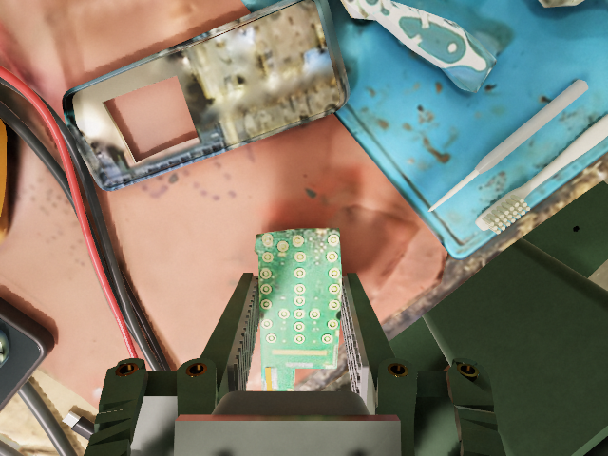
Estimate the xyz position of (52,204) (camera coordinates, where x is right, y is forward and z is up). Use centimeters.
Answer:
(-12.6, 20.0, 1.2)

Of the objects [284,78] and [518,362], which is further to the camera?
[518,362]

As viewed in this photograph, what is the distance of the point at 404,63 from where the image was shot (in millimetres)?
181

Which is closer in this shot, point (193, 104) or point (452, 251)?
point (193, 104)

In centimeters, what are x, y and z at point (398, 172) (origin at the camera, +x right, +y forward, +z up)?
(4.7, 19.6, 2.7)

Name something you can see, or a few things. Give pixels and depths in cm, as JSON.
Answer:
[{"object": "white pick", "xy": [567, 98], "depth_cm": 18.0}, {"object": "green circuit board", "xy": [310, 290], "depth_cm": 18.2}, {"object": "charging cable plug", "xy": [85, 431], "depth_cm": 23.8}, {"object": "small white brush", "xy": [509, 202], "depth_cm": 19.2}]

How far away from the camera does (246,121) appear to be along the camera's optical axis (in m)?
0.182

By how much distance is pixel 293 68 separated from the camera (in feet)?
0.576

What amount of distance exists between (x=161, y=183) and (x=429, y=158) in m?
0.133

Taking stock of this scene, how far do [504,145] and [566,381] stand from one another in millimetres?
197

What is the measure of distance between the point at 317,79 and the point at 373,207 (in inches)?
2.66

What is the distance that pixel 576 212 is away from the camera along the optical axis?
0.768 m

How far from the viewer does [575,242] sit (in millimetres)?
787

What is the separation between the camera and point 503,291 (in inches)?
15.27

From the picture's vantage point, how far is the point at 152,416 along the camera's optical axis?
11.2 cm

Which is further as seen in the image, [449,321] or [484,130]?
[449,321]

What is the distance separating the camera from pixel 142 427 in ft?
0.372

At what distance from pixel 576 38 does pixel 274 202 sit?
156mm
